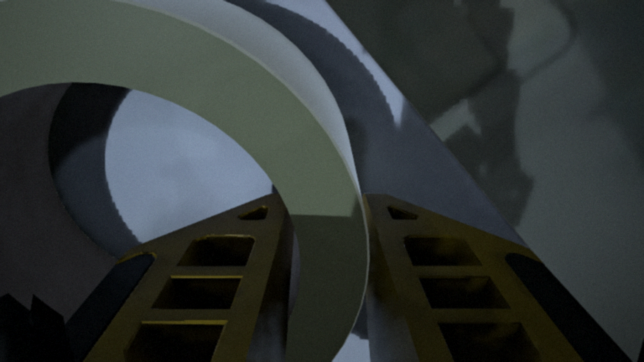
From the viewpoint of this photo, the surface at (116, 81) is 3.1 inches away.
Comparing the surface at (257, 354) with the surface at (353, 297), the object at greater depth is the surface at (353, 297).
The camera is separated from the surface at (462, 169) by 5.5 inches.
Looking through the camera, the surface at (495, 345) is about 2.5 inches away.
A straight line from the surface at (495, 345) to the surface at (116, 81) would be 2.9 inches long.
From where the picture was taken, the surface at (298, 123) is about 3.3 inches away.
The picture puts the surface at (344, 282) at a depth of 3.8 inches.
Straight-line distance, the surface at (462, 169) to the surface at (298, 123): 2.9 inches.
